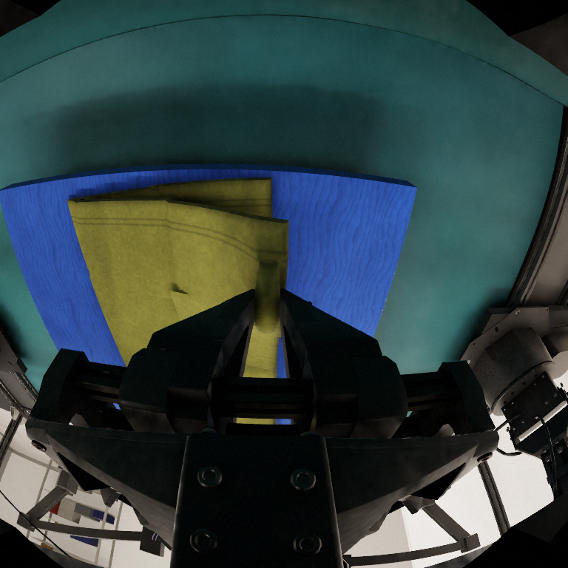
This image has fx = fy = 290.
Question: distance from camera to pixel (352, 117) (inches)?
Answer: Looks like 8.7 in.

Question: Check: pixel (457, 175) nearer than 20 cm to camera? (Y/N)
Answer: N

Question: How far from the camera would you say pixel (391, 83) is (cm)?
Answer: Around 20.1 cm.

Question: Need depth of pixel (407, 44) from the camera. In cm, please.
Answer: It's roughly 17.9 cm from the lens.

